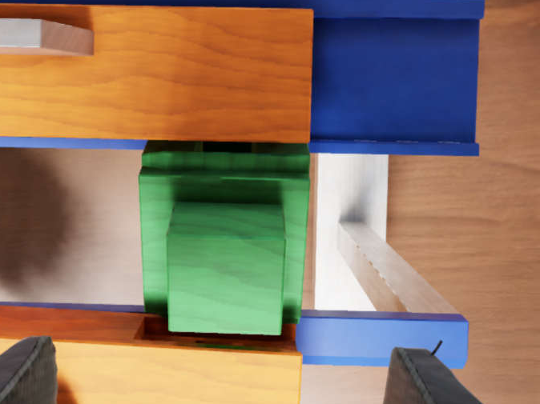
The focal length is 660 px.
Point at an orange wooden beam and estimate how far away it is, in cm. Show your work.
Position in the image: (179, 47)
Edges: (116, 139), (119, 5)
Size in pixels = √((119 − 116)² + (139 − 5)²) = 134 px
True size ≈ 2.6 cm
Distance from the camera = focal length × true size ÷ size in pixels = 660 × 2.6 ÷ 134 = 12.8 cm
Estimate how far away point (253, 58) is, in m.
0.127
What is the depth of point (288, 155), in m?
0.131
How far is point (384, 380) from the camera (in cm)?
30.3
